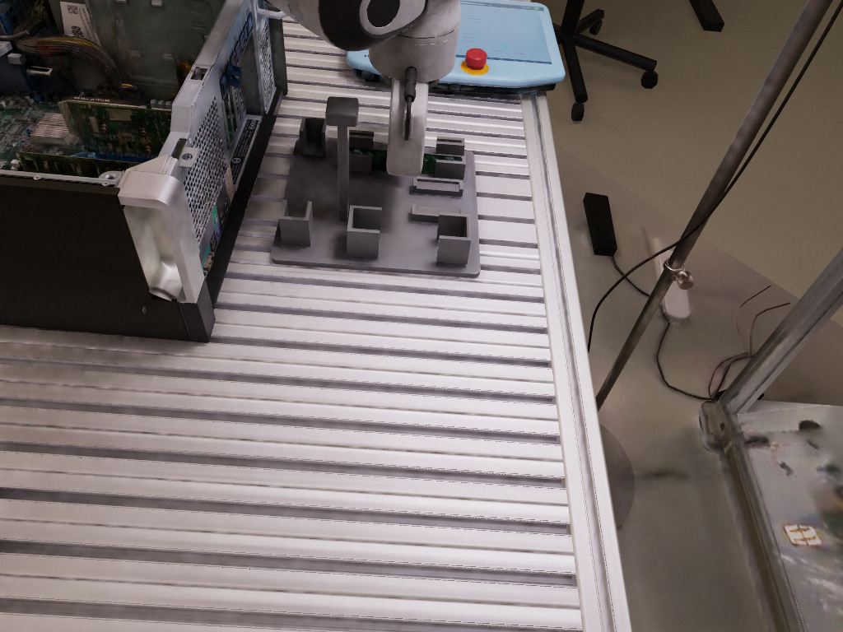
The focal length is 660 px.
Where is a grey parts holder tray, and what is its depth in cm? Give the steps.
Position in the image: (351, 197)
Endpoints: (287, 179), (476, 192)
Apparent span = sqrt((476 - 287)**2 + (192 - 179)**2) = 189 px
Real span ~ 22.0 cm
Distance from the camera = focal length * real span / apparent span = 660 * 22.0 / 189 = 76.8 cm
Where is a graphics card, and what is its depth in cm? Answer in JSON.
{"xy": [111, 115], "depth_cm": 68.0}
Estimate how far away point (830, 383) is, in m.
1.510
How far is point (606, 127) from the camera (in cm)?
208.7
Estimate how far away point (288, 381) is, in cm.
60.4
